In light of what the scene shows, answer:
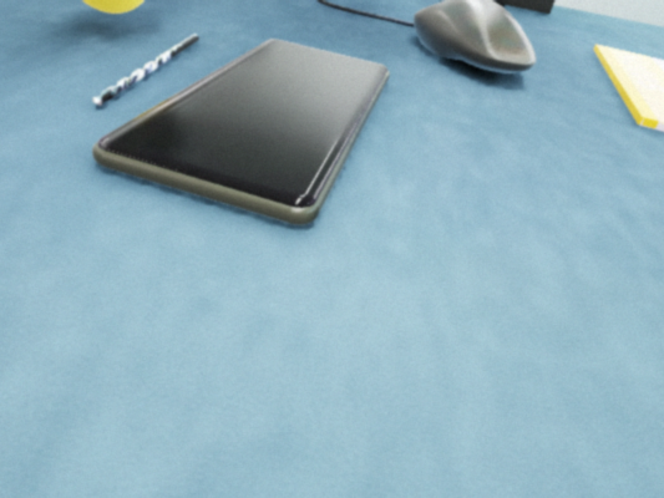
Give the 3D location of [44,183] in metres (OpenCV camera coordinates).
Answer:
(-0.087, -0.020, 0.151)

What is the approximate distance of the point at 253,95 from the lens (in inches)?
8.34

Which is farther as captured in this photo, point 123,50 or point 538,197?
point 123,50

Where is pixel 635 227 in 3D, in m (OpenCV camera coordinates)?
(0.117, -0.008, 0.192)

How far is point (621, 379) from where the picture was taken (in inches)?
4.91

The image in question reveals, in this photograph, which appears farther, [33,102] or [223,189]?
[33,102]

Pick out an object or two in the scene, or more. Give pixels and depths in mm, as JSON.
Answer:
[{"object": "black smartphone", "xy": [254, 143], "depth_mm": 175}, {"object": "computer mouse", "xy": [449, 23], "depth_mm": 327}]

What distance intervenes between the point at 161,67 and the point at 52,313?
17.1 centimetres

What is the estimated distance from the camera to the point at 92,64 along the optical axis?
0.235 m

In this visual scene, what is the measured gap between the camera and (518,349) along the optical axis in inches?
5.01

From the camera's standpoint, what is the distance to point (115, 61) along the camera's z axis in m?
0.242

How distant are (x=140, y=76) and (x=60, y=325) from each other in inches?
5.98

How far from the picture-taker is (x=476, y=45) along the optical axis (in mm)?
309

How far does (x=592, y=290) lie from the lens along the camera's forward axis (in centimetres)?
15.3

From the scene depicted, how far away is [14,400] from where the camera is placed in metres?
0.094

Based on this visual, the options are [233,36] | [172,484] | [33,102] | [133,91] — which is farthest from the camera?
[233,36]

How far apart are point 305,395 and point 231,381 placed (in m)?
0.016

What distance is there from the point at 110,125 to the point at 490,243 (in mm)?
146
